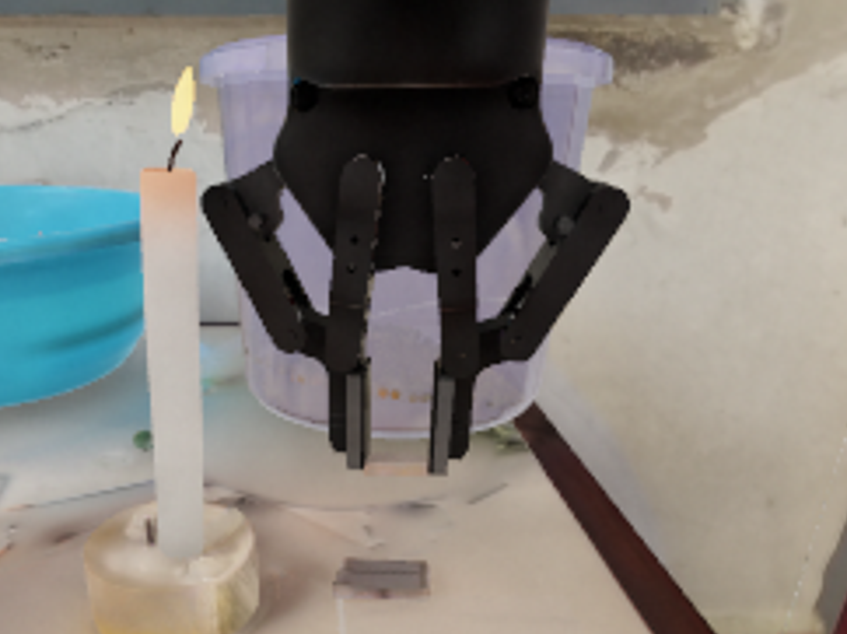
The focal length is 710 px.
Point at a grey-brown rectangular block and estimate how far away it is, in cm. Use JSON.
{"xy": [348, 579], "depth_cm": 24.1}
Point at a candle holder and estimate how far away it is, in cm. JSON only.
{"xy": [159, 600], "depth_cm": 20.5}
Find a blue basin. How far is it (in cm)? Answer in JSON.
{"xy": [78, 281], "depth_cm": 36.7}
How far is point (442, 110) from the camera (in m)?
0.205
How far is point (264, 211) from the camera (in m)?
0.230
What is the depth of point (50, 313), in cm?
36.4
